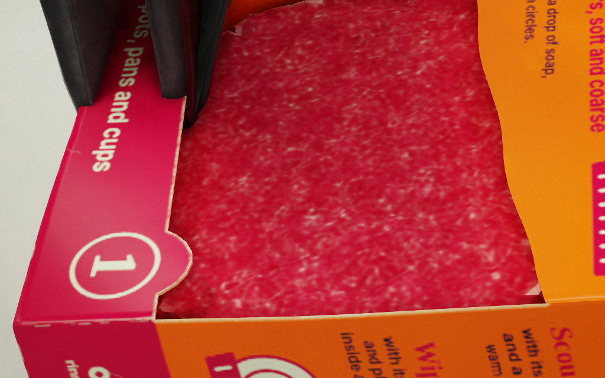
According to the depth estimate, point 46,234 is thirty-two centimetres from the camera.
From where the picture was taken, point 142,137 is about thirty-four centimetres away.
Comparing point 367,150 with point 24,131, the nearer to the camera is point 367,150.
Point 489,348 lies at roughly twenty-nine centimetres from the camera.
